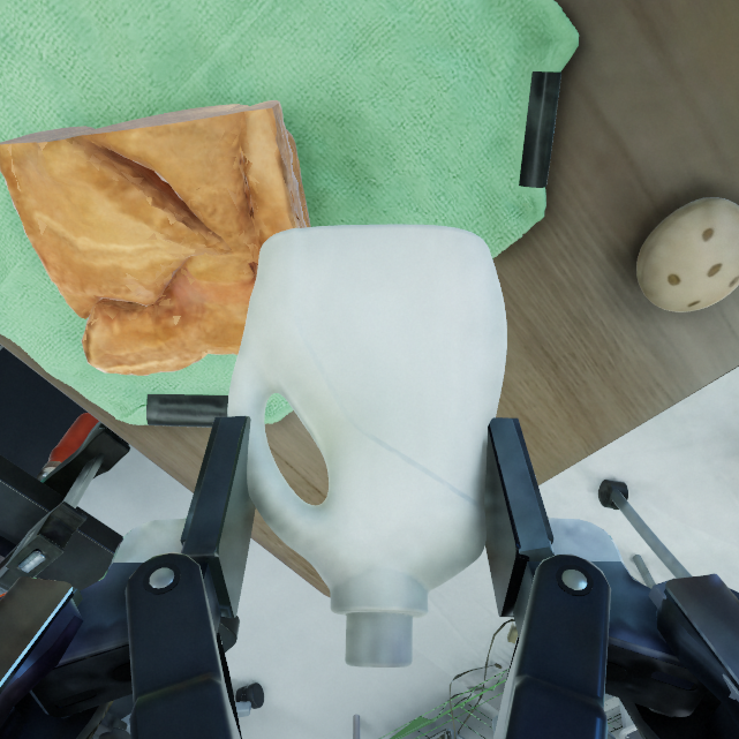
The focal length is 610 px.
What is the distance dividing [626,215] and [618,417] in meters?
0.120

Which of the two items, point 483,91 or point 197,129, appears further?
point 483,91

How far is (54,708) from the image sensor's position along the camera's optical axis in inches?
3.78

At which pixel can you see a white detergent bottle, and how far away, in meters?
[425,348], 0.130 meters

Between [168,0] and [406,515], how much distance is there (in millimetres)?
238

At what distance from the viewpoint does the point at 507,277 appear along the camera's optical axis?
312 millimetres

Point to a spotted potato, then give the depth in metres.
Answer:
(726,241), 0.276 metres

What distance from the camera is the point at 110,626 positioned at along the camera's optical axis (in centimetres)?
9.5

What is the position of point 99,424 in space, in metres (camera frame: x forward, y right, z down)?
(0.422, -0.187, 0.039)

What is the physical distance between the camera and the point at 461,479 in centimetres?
12.2

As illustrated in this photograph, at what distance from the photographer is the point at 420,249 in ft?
0.459

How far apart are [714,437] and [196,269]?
4.175 feet

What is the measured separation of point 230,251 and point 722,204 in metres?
0.218

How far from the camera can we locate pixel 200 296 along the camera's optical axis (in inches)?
9.90

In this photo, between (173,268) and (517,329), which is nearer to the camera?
(173,268)

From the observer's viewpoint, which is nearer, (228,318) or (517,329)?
(228,318)

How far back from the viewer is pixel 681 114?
10.92 inches

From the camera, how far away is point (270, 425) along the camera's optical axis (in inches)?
13.87

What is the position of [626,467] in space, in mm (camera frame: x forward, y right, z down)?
(1272, 536, 205)
